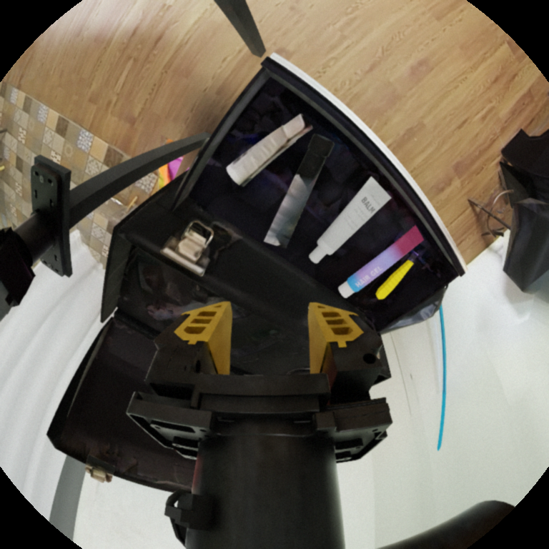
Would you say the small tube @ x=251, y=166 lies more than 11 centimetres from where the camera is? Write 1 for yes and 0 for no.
1
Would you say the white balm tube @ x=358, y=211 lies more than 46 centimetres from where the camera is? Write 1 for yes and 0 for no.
0
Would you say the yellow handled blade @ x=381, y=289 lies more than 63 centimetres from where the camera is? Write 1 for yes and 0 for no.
0
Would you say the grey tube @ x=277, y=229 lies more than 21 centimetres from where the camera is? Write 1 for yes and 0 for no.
1
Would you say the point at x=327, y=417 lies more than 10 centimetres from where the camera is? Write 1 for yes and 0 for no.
0
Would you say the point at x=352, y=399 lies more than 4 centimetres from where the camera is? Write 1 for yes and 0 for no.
1
